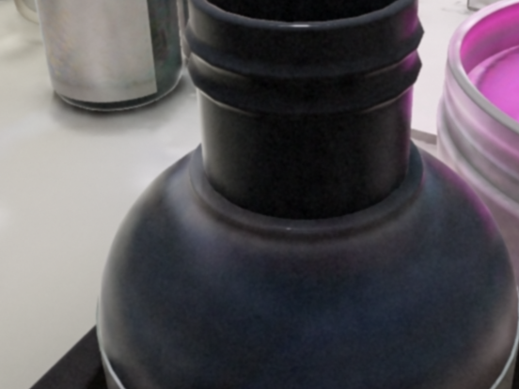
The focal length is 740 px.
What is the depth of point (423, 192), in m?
0.077
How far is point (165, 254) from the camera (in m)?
0.074
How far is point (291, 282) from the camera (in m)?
0.068
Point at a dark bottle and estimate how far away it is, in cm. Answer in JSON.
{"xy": [283, 343], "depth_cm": 6.6}
